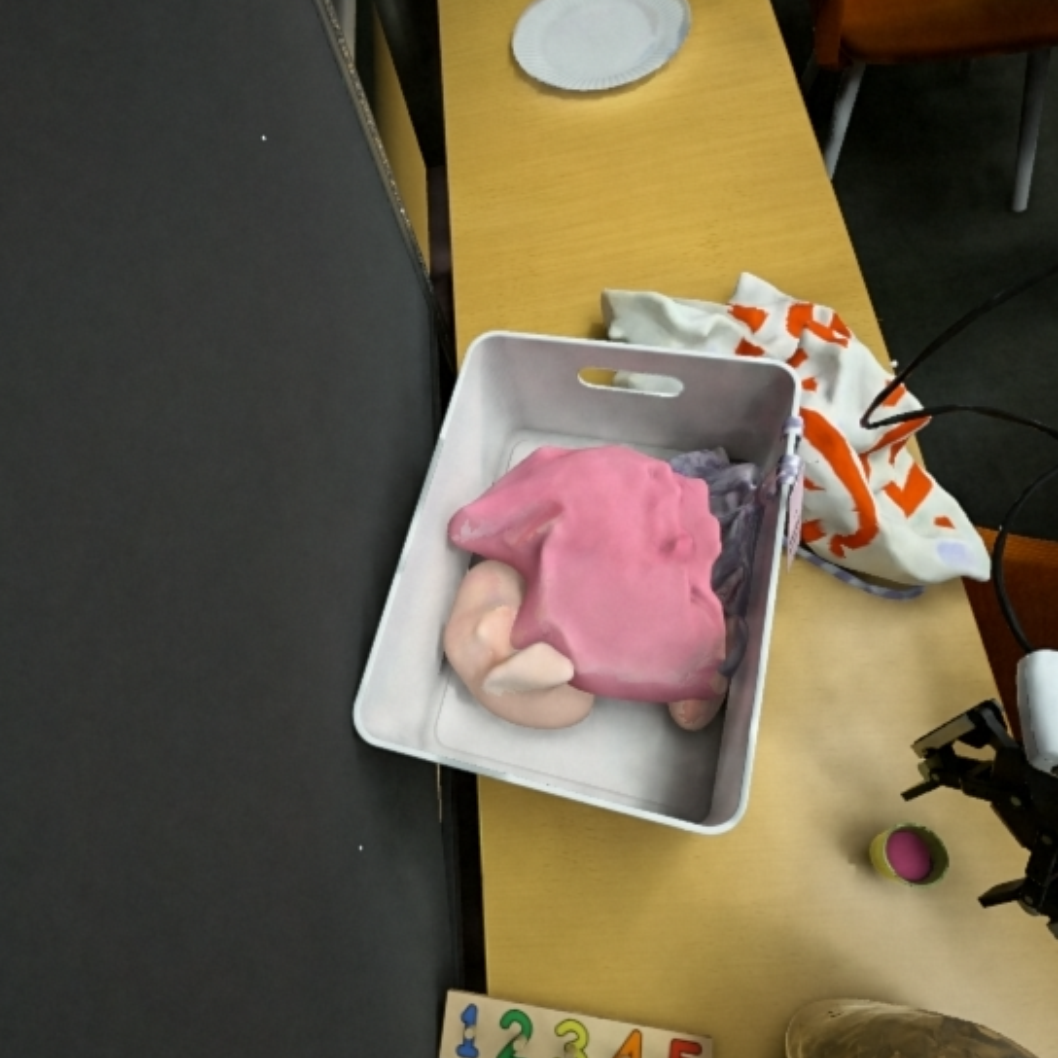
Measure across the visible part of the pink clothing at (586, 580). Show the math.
Real size ≈ 20.9 cm
Edges: (579, 449), (593, 694)
Size in the image = √((593 - 579)² + (694 - 449)²) = 245 px
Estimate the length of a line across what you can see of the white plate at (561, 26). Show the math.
Real size ≈ 24.2 cm
Edges: (513, 33), (687, 33)
Size in the image = 687 - 513 = 174 px
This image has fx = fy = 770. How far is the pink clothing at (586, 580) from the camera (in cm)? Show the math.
Distance = focal length × real size / size in the image = 770 × 20.9 / 245 = 65.7 cm
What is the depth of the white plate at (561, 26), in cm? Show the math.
Distance = focal length × real size / size in the image = 770 × 24.2 / 174 = 107.1 cm
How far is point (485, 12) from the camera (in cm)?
115.1
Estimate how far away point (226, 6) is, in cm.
48.2
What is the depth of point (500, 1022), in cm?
62.1
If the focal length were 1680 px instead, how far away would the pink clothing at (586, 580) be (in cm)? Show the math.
Distance = focal length × real size / size in the image = 1680 × 20.9 / 245 = 143.3 cm
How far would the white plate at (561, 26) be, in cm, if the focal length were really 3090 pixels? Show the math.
Distance = focal length × real size / size in the image = 3090 × 24.2 / 174 = 429.8 cm
